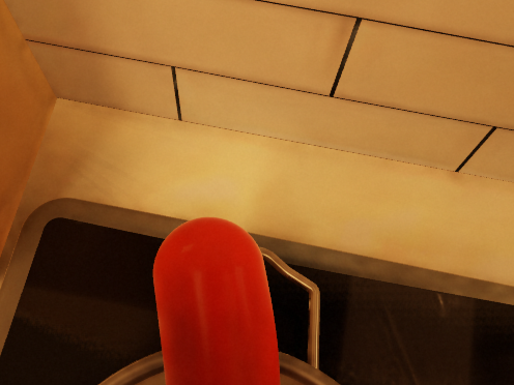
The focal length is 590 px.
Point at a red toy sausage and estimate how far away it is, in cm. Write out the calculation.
Location: (227, 380)
Edges: (160, 337), (275, 326)
Span in pixels = sqrt((275 - 160)^2 + (337 - 326)^2) = 116 px
True span: about 2.6 cm
Depth = focal length * true span / span in pixels = 590 * 2.6 / 116 = 13.2 cm
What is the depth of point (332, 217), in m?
0.200
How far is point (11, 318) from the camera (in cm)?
18.3
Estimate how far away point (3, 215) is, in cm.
19.1
